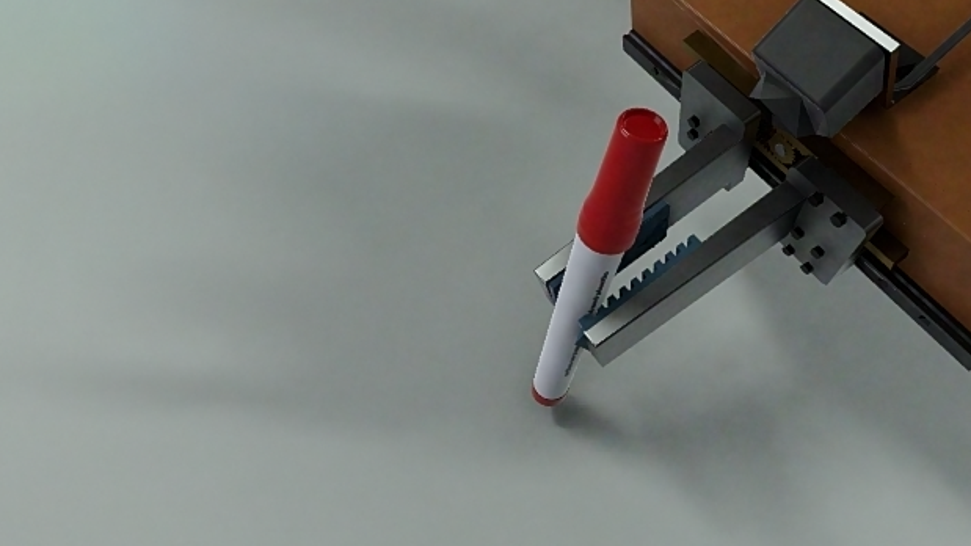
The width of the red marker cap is 1.1cm.
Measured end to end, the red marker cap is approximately 3.3cm.
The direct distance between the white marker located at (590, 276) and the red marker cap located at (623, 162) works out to 3.7cm.
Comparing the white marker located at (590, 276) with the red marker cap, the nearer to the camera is the red marker cap.
